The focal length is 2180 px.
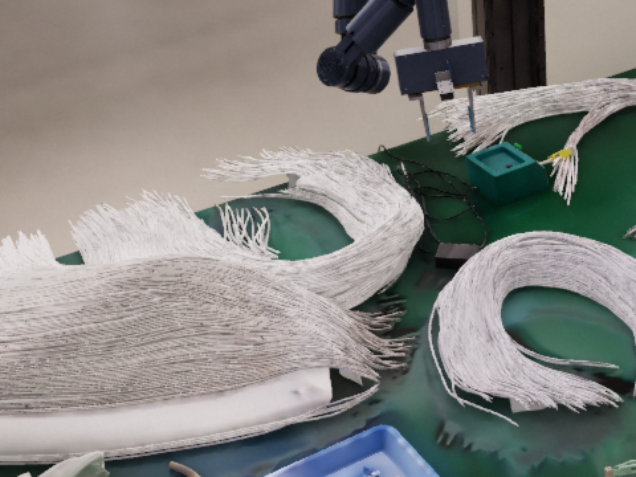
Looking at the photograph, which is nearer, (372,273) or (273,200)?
(372,273)

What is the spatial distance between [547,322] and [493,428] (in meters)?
0.29

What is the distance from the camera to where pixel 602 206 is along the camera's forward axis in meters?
3.96

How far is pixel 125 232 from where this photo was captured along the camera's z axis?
12.872 feet

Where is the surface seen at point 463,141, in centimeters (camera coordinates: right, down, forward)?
(27.9, -18.8, 419.0)

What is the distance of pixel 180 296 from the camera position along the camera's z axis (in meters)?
3.60

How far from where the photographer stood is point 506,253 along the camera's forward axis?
374.4cm

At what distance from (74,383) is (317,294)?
460 millimetres

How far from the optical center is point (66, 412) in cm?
346.8

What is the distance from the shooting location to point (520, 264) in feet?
12.32

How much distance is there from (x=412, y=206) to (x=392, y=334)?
0.30 meters

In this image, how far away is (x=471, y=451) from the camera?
341.6 centimetres

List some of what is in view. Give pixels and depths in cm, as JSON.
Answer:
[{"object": "teal machine", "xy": [514, 183], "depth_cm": 397.4}]

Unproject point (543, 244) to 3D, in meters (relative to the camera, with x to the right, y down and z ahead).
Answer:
(0.391, 0.010, 3.761)

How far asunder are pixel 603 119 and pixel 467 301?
71.3cm

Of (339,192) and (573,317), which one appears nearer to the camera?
(573,317)

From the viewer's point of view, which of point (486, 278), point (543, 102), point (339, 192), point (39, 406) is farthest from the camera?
point (543, 102)

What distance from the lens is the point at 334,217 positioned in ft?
13.14
